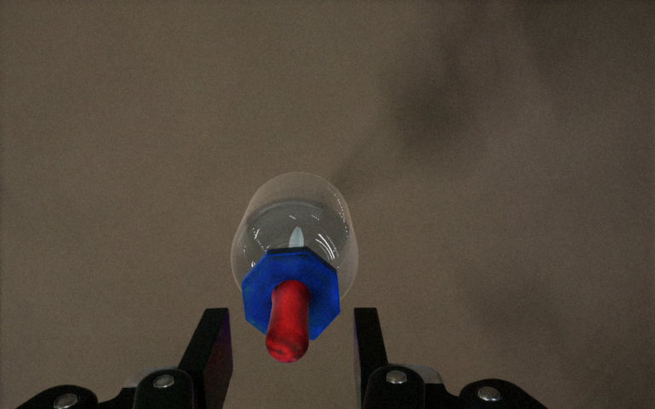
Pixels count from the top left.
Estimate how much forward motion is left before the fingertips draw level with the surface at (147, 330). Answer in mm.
130 millimetres
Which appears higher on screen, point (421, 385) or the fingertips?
the fingertips
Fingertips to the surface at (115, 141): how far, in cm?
16.6 centimetres
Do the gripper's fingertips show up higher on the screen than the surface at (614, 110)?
no
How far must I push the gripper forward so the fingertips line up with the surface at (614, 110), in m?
0.130 metres
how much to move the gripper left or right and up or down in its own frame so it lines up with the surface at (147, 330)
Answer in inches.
left 3.5 inches / down 2.5 inches
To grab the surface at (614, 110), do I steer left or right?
right
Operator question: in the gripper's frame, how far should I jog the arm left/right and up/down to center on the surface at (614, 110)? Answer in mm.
right 161 millimetres / up 59 millimetres
